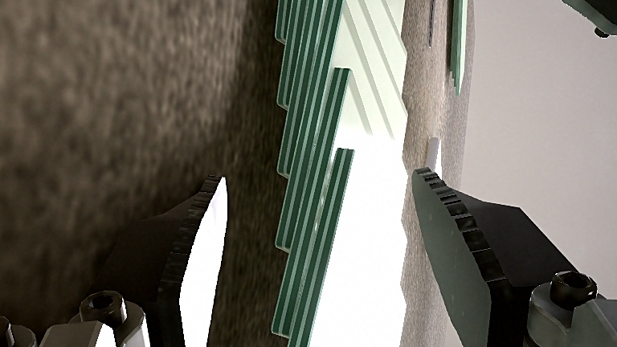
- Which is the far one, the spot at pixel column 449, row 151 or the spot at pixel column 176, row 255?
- The spot at pixel column 449, row 151
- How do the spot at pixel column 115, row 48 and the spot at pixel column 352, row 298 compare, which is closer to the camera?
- The spot at pixel column 115, row 48
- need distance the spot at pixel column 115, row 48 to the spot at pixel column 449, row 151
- 33.4 inches
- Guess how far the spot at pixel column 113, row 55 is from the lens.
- 3.9 inches
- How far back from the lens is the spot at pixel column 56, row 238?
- 3.5 inches
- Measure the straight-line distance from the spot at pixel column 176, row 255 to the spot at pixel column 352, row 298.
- 2.7 inches
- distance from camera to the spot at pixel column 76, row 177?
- 3.7 inches
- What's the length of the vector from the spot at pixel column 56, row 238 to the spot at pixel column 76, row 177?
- 0.4 inches
